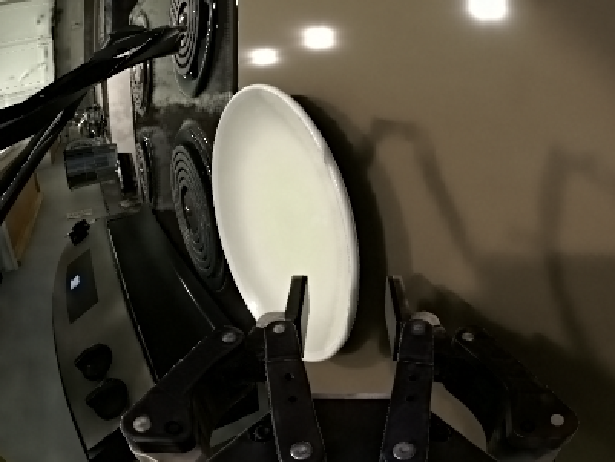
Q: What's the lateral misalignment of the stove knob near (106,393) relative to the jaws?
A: Left 0.287 metres.
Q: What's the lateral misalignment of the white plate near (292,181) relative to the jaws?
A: Left 0.037 metres.
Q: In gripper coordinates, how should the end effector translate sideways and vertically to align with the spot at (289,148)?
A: Left 0.038 metres, up 0.050 metres.
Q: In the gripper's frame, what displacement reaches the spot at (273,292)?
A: Left 0.060 metres, down 0.077 metres, forward 0.110 metres.
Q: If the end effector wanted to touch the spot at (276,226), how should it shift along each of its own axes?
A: Left 0.054 metres, down 0.018 metres, forward 0.117 metres.
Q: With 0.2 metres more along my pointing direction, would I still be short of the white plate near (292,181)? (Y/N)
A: N.
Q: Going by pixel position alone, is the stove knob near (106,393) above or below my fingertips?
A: Below.
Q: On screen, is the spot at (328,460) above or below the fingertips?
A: Below.
